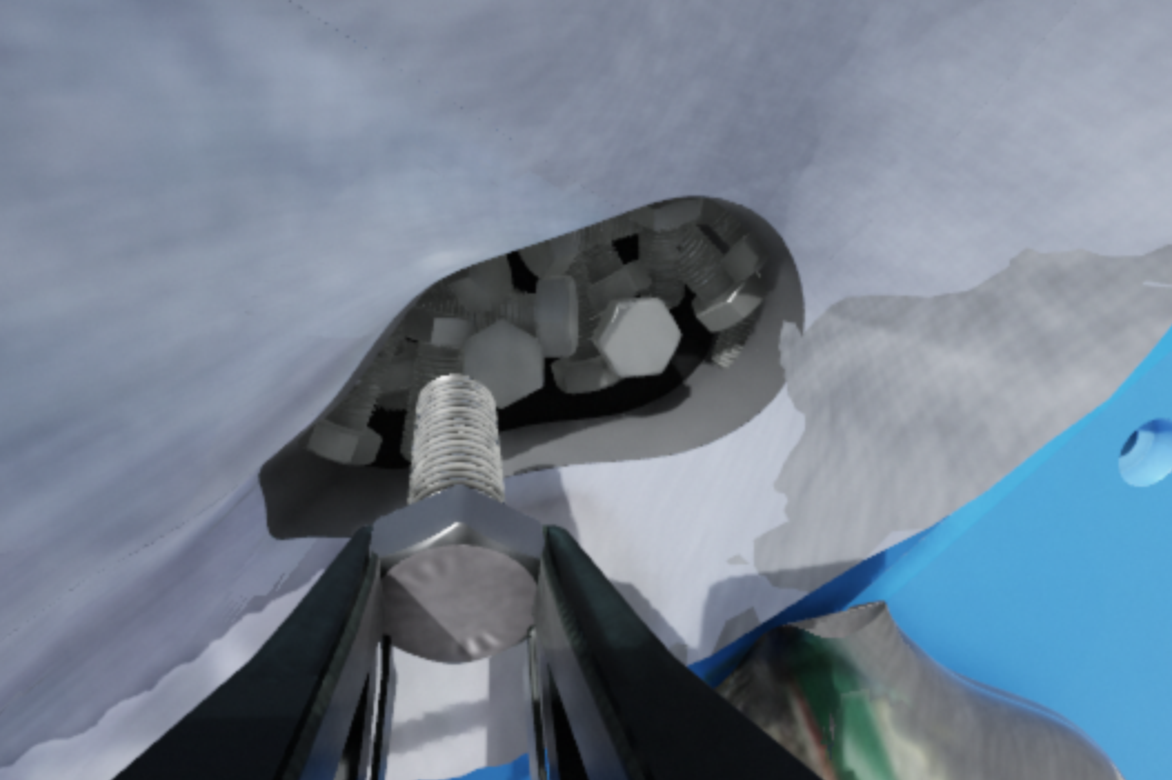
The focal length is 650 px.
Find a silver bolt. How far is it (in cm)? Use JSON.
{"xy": [468, 538], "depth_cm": 8.2}
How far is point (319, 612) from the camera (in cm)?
7.0
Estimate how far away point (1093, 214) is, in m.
0.112
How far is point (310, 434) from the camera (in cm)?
19.5
